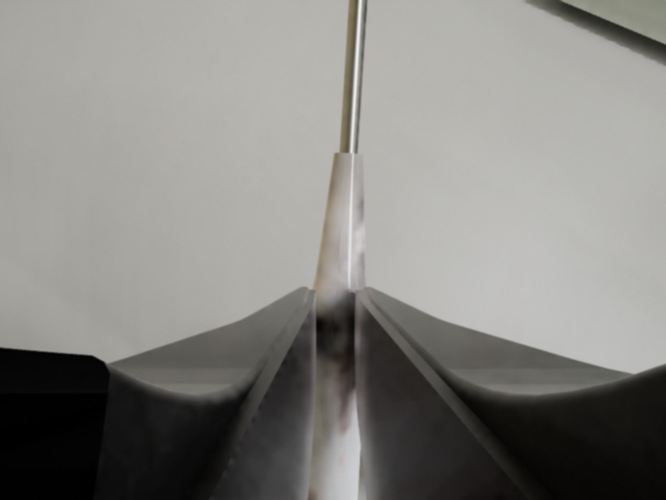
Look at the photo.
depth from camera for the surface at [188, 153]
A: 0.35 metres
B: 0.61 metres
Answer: A
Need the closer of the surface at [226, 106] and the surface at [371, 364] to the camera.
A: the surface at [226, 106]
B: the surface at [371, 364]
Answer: B
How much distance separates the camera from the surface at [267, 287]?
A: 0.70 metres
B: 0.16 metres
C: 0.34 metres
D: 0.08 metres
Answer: C
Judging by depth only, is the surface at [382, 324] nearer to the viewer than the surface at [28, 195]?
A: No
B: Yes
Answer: B
